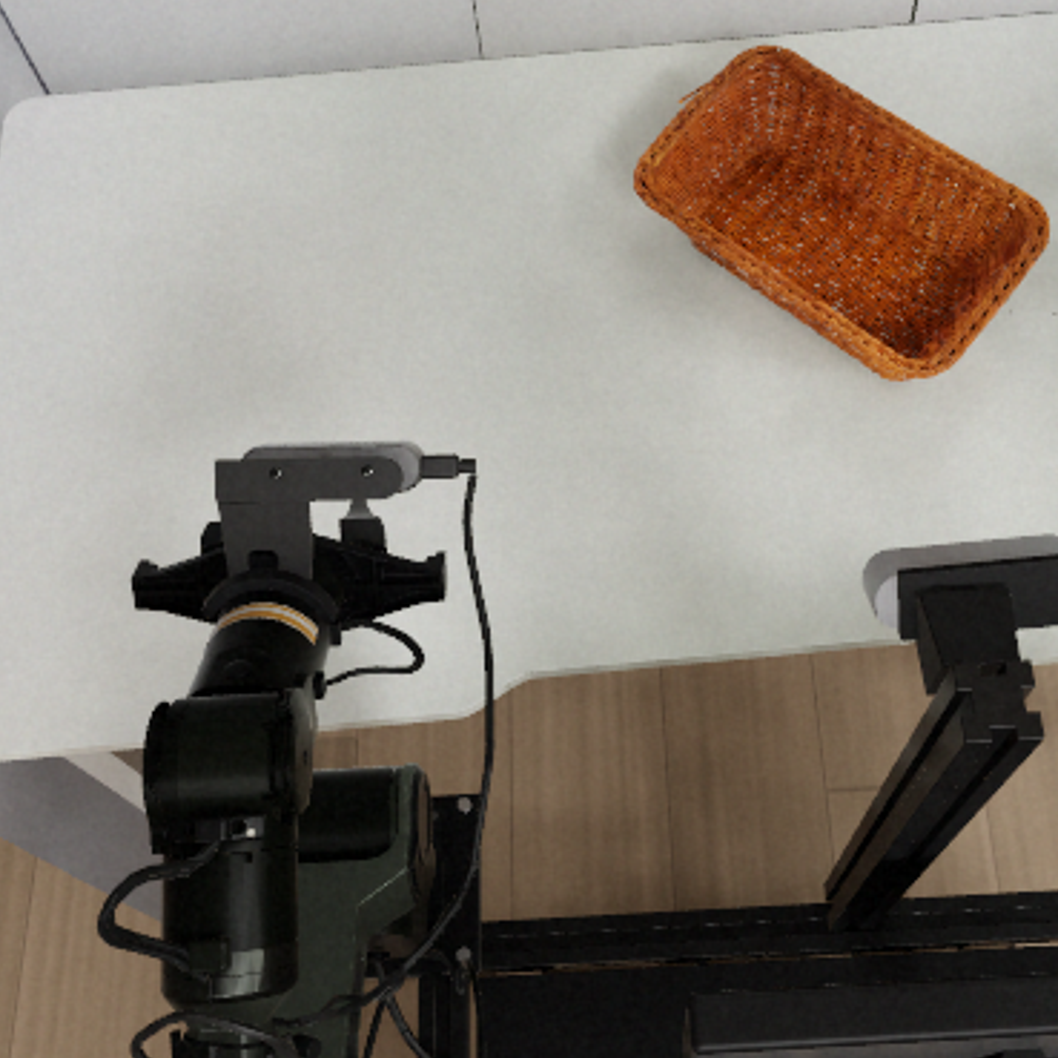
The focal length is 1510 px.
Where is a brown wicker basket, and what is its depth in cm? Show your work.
Pixel: (692, 193)
Endpoints: (677, 100), (997, 313)
Size in the image = √((997 - 677)² + (313 - 100)²) = 384 px
Actual size ≈ 31.1 cm
Depth = focal length · actual size / size in the image = 1510 · 31.1 / 384 = 122.3 cm
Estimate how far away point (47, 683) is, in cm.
110.9
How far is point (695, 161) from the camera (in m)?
1.25
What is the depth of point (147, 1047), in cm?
167.6
